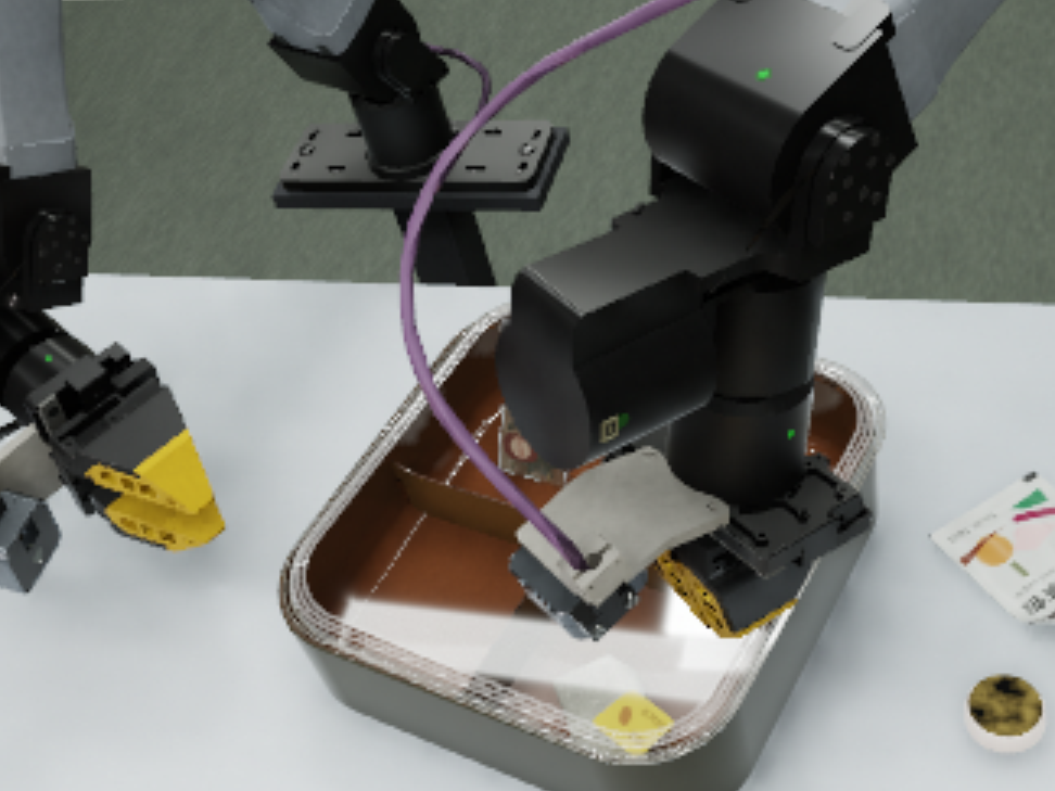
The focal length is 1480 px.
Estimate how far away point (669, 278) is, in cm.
50.5
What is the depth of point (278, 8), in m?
0.918
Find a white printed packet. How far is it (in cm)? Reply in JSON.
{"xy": [1017, 535], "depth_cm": 75.6}
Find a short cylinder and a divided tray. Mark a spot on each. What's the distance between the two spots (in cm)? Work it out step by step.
Short cylinder: at (1011, 698), depth ≈ 68.7 cm
Divided tray: at (522, 756), depth ≈ 70.0 cm
Gap across the image ≈ 22.8 cm
Depth gap = 70.0 - 68.7 = 1.3 cm
Distance = sqrt(gap across the image^2 + depth gap^2) = sqrt(22.8^2 + 1.3^2) = 22.8 cm
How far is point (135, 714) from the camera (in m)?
0.813
